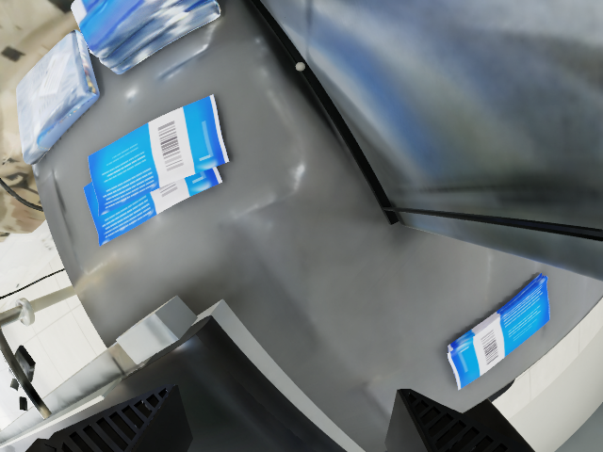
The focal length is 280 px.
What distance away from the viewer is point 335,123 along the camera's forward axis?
186mm

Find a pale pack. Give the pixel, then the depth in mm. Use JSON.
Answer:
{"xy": [64, 66], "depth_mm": 162}

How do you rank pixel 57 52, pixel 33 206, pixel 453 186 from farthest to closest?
pixel 33 206
pixel 57 52
pixel 453 186

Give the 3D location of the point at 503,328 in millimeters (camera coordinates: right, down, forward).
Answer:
(184, 93, 192)

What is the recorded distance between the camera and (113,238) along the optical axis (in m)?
0.191

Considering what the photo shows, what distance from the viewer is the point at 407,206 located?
0.513 ft

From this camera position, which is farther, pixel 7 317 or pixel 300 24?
pixel 7 317

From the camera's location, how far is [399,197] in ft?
0.527

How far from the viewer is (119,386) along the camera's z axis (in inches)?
4.94

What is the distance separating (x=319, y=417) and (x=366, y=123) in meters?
0.229

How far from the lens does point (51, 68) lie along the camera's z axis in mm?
161

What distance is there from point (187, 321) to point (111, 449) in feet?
0.328

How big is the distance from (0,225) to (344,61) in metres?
0.796

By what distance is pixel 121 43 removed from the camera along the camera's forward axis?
0.148 meters

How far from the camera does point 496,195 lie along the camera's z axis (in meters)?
0.071

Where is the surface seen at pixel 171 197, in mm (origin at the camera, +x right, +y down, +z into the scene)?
(-98, -22, 190)

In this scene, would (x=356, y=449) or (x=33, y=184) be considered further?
(x=33, y=184)

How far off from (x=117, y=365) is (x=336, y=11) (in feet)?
0.729
